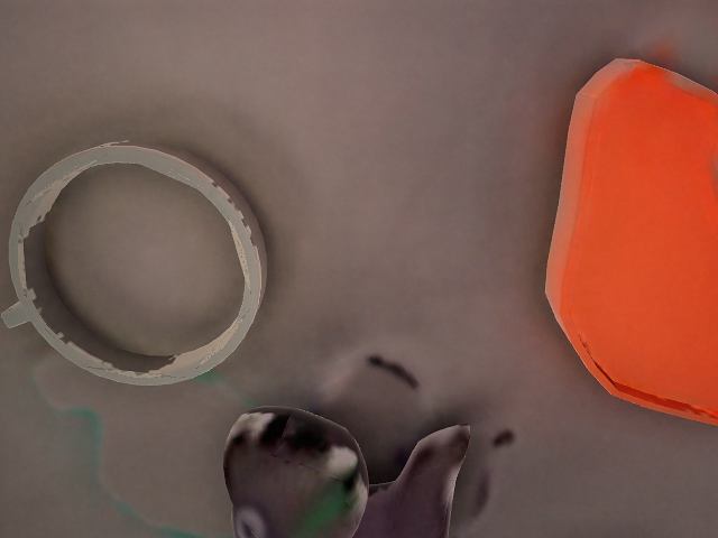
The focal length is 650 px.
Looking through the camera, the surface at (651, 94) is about 9.3 centimetres away.
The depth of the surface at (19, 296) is 10.8 centimetres.
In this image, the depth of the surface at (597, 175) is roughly 9.7 centimetres.
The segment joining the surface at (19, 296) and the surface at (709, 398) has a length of 11.7 centimetres.
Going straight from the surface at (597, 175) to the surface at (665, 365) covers 3.5 centimetres.
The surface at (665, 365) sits 10.8 centimetres from the camera.
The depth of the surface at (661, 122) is 9.4 centimetres.
